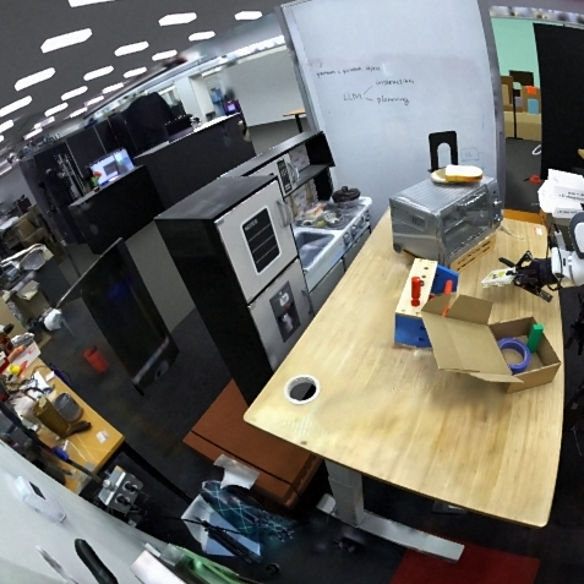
Operator: Depth check: which is nearer the camera, the surface at (414, 179) or the brown carton box located at (476, 349)?
[1] the surface at (414, 179)
[2] the brown carton box located at (476, 349)
Robot: 2
Operator: What's the 3D distance the surface at (312, 91) to the brown carton box located at (476, 349)?
[1] 5.2 feet
[2] 2.2 feet
[3] 3.4 feet
Robot: 1
Operator: I want the one farther from the camera, the silver toaster oven located at (434, 208) or the surface at (312, 91).
[1] the silver toaster oven located at (434, 208)
[2] the surface at (312, 91)
Robot: 2
Operator: The surface at (397, 149) — depth?
[1] 5.7 feet
[2] 9.5 feet
Robot: 1
Operator: The surface at (235, 431) is how far from the camera?
[1] 2.7 feet
[2] 4.9 feet
Robot: 2
Operator: Estimate the distance from the camera to the wooden stand located at (490, 243).
[1] 3.6 feet
[2] 1.9 feet
Robot: 1
